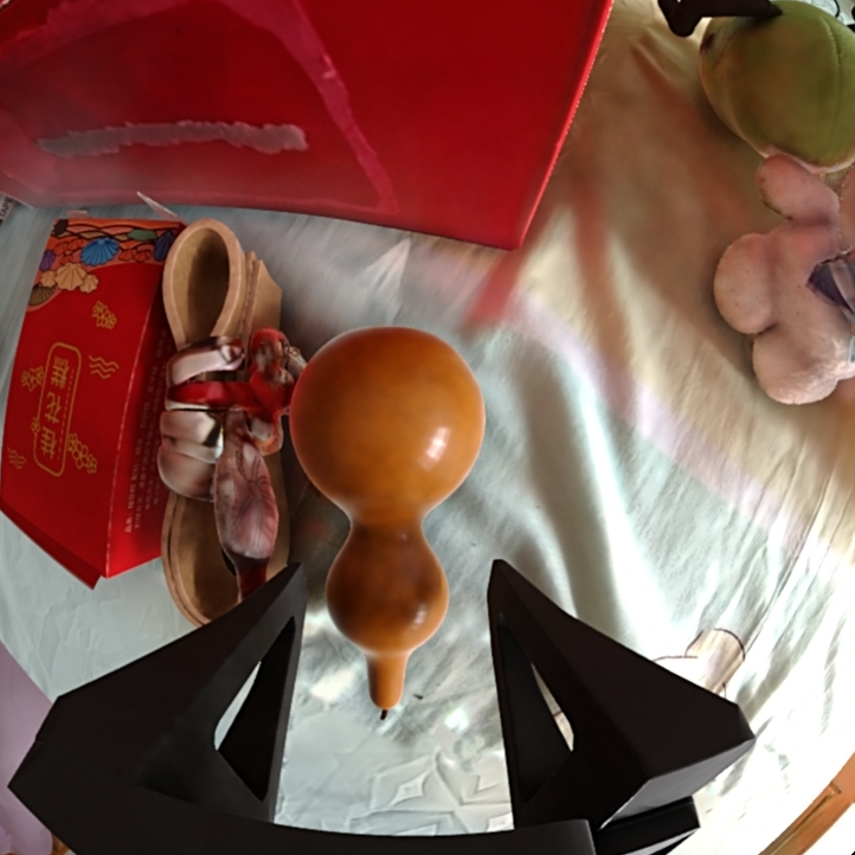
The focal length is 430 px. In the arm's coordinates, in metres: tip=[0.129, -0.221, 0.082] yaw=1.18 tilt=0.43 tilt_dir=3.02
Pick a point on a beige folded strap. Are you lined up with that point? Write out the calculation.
Beige folded strap: pixel (230, 429)
Spot straight below the gripper: (407, 551)
Error right in the picture ≈ -0.044 m
Error up in the picture ≈ 0.039 m
Picture right, in the arm's axes = (cos(yaw), sin(yaw)) = (cos(1.18), sin(1.18)) = (0.381, 0.925)
Picture up, in the arm's axes = (-sin(yaw), cos(yaw)) = (-0.925, 0.381)
Move = error right × picture right + error up × picture up = -0.044 × (0.381, 0.925) + 0.039 × (-0.925, 0.381) = (-0.053, -0.026) m
New position = tip + move = (0.129, -0.221) + (-0.053, -0.026) = (0.076, -0.247) m
Length of the move = √((-0.053)² + (-0.026)²) = 0.059 m
Lined up (within 0.02 m)? 0.059 ≥ 0.02, so no
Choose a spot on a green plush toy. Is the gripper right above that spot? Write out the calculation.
Green plush toy: pixel (780, 83)
Spot straight below the gripper: (407, 551)
Error right in the picture ≈ 0.112 m
Error up in the picture ≈ 0.143 m
Picture right, in the arm's axes = (cos(yaw), sin(yaw)) = (cos(1.18), sin(1.18)) = (0.381, 0.925)
Picture up, in the arm's axes = (-sin(yaw), cos(yaw)) = (-0.925, 0.381)
Move = error right × picture right + error up × picture up = 0.112 × (0.381, 0.925) + 0.143 × (-0.925, 0.381) = (-0.090, 0.158) m
New position = tip + move = (0.129, -0.221) + (-0.090, 0.158) = (0.039, -0.063) m
Length of the move = √((-0.090)² + 0.158²) = 0.182 m
Lined up (within 0.02 m)? 0.182 ≥ 0.02, so no
